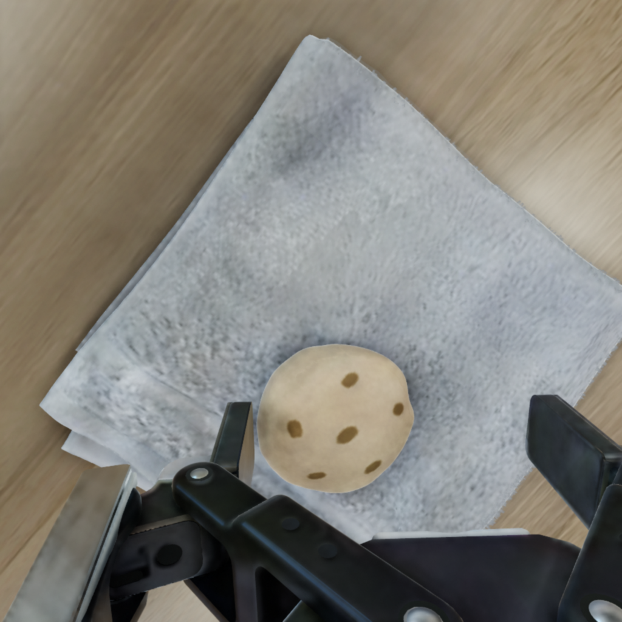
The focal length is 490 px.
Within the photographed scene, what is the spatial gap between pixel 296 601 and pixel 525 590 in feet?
0.138

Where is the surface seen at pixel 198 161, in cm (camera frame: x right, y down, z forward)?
(-4.4, -5.8, 19.1)

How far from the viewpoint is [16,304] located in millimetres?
194

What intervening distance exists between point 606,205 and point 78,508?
212 millimetres

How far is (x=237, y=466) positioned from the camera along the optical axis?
11.5 centimetres

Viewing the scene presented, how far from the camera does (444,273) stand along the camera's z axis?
17.8 centimetres

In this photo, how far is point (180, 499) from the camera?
0.102 m

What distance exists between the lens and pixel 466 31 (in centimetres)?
18.9

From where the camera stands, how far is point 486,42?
190 mm

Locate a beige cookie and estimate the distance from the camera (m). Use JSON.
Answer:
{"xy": [325, 405], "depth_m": 0.151}

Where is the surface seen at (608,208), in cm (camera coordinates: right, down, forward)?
(12.1, -4.2, 20.0)

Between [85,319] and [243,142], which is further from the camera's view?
[85,319]

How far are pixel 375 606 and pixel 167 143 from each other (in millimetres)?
173

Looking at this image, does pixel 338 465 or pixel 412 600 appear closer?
pixel 412 600

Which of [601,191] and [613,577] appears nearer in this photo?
[613,577]

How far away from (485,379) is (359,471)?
0.063 metres

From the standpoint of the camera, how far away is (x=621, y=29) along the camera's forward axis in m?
0.191

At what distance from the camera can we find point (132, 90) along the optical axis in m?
0.186
